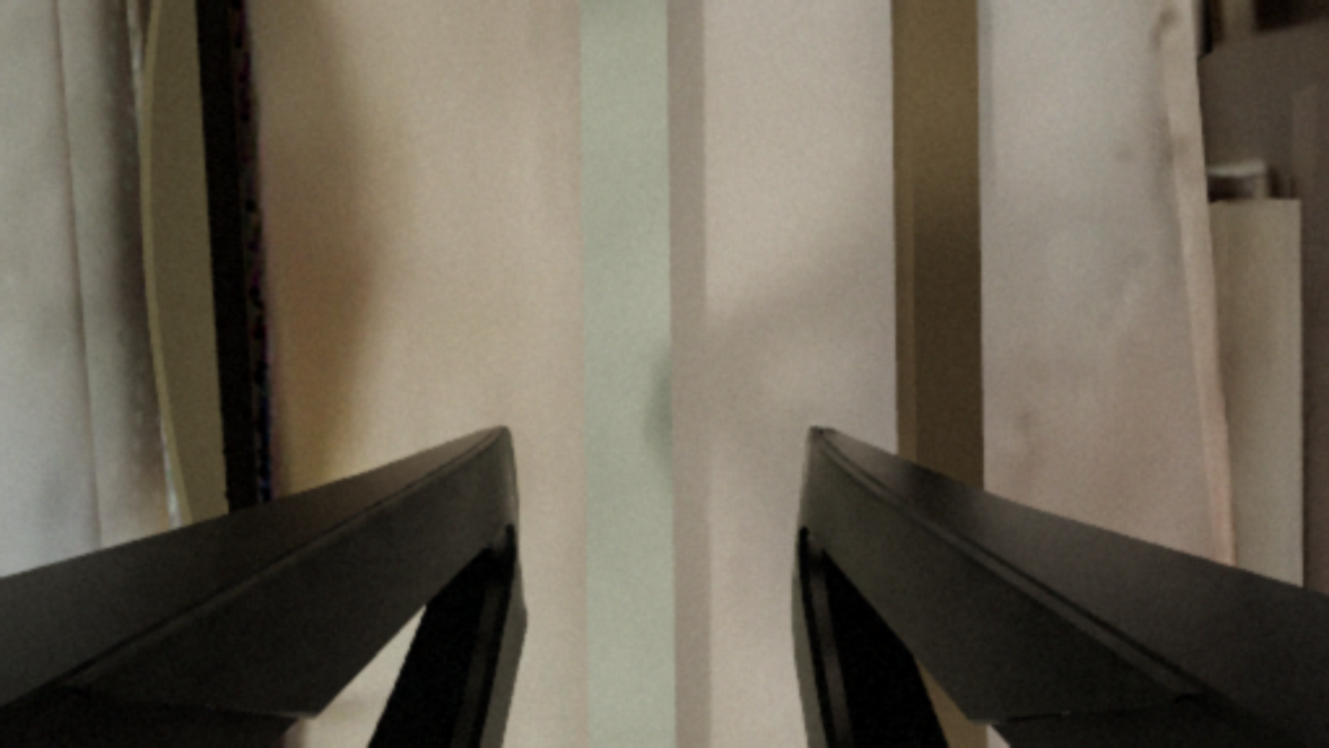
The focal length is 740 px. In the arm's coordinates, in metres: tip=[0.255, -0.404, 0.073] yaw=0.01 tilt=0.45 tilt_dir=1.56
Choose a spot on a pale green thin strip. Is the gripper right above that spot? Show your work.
Pale green thin strip: at (629, 112)
Spot straight below the gripper: (653, 451)
Error right in the picture ≈ -0.004 m
Error up in the picture ≈ 0.055 m
Picture right, in the arm's axes = (cos(yaw), sin(yaw)) = (cos(0.01), sin(0.01)) = (1.000, 0.010)
Picture up, in the arm's axes = (-sin(yaw), cos(yaw)) = (-0.010, 1.000)
Move = error right · picture right + error up · picture up = -0.004 · (1.000, 0.010) + 0.055 · (-0.010, 1.000) = (-0.005, 0.055) m
New position = tip + move = (0.255, -0.404) + (-0.005, 0.055) = (0.250, -0.349) m
Length of the move = √((-0.005)² + 0.055²) = 0.055 m
Lined up (within 0.02 m)? 0.055 ≥ 0.02, so no
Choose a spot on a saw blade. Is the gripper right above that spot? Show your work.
Saw blade: at (188, 123)
Spot straight below the gripper: (653, 451)
Error right in the picture ≈ -0.073 m
Error up in the picture ≈ 0.052 m
Picture right, in the arm's axes = (cos(yaw), sin(yaw)) = (cos(0.01), sin(0.01)) = (1.000, 0.010)
Picture up, in the arm's axes = (-sin(yaw), cos(yaw)) = (-0.010, 1.000)
Move = error right · picture right + error up · picture up = -0.073 · (1.000, 0.010) + 0.052 · (-0.010, 1.000) = (-0.074, 0.051) m
New position = tip + move = (0.255, -0.404) + (-0.074, 0.051) = (0.181, -0.353) m
Length of the move = √((-0.074)² + 0.051²) = 0.090 m
Lined up (within 0.02 m)? 0.090 ≥ 0.02, so no
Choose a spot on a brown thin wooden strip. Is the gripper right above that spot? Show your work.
Brown thin wooden strip: at (948, 380)
Spot straight below the gripper: (653, 451)
Error right in the picture ≈ 0.048 m
Error up in the picture ≈ 0.013 m
Picture right, in the arm's axes = (cos(yaw), sin(yaw)) = (cos(0.01), sin(0.01)) = (1.000, 0.010)
Picture up, in the arm's axes = (-sin(yaw), cos(yaw)) = (-0.010, 1.000)
Move = error right · picture right + error up · picture up = 0.048 · (1.000, 0.010) + 0.013 · (-0.010, 1.000) = (0.048, 0.013) m
New position = tip + move = (0.255, -0.404) + (0.048, 0.013) = (0.303, -0.391) m
Length of the move = √(0.048² + 0.013²) = 0.050 m
Lined up (within 0.02 m)? 0.050 ≥ 0.02, so no
